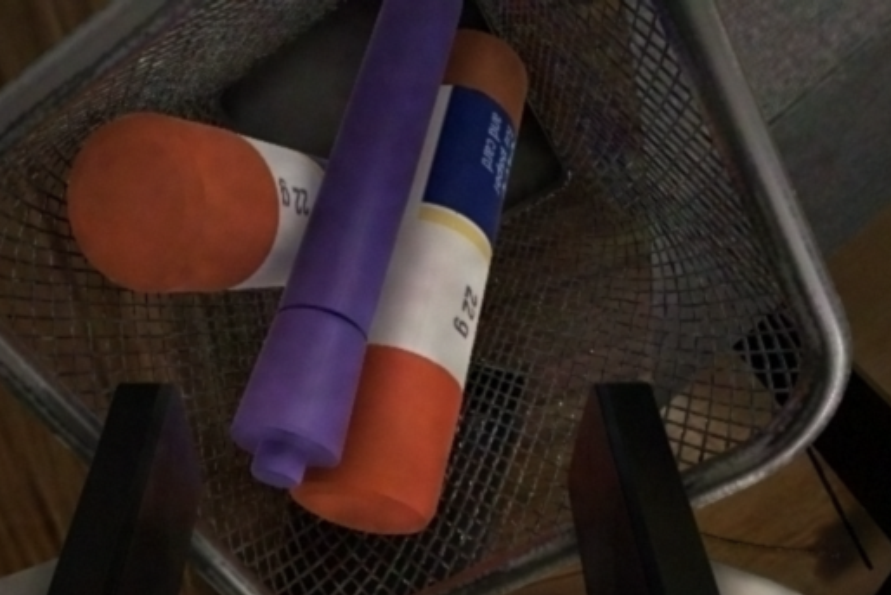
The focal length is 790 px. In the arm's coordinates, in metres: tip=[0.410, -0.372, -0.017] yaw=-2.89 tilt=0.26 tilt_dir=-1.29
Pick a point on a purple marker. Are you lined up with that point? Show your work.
Purple marker: pixel (288, 384)
Going straight down, the gripper lands at: (389, 291)
Error right in the image ≈ -0.014 m
Error up in the image ≈ -0.004 m
Image right, in the arm's axes = (cos(yaw), sin(yaw)) = (cos(-2.89), sin(-2.89)) = (-0.969, -0.249)
Image up, in the arm's axes = (-sin(yaw), cos(yaw)) = (0.249, -0.969)
Move = error right · image right + error up · image up = -0.014 · (-0.969, -0.249) + (-0.004) · (0.249, -0.969) = (0.013, 0.007) m
Target = tip + move = (0.410, -0.372) + (0.013, 0.007) = (0.423, -0.365) m
Distance to move = √(0.013² + 0.007²) = 0.015 m
Lined up (within 0.02 m)? 0.015 < 0.02, so yes
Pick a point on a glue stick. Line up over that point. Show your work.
Glue stick: pixel (186, 198)
Going straight down, the gripper lands at: (389, 291)
Error right in the image ≈ -0.028 m
Error up in the image ≈ 0.024 m
Image right, in the arm's axes = (cos(yaw), sin(yaw)) = (cos(-2.89), sin(-2.89)) = (-0.969, -0.249)
Image up, in the arm's axes = (-sin(yaw), cos(yaw)) = (0.249, -0.969)
Move = error right · image right + error up · image up = -0.028 · (-0.969, -0.249) + 0.024 · (0.249, -0.969) = (0.033, -0.016) m
Target = tip + move = (0.410, -0.372) + (0.033, -0.016) = (0.443, -0.388) m
Distance to move = √(0.033² + (-0.016)²) = 0.037 m
Already lined up (within 0.02 m)? 0.037 ≥ 0.02, so no
